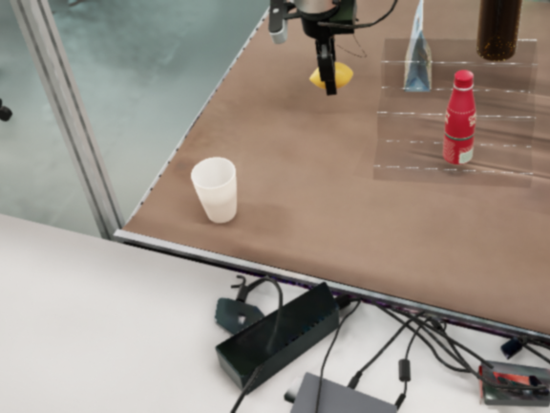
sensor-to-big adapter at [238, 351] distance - 1.2 m
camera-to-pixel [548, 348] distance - 1.3 m
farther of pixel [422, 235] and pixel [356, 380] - pixel [422, 235]
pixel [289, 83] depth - 1.8 m
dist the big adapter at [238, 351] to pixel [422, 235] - 0.4 m
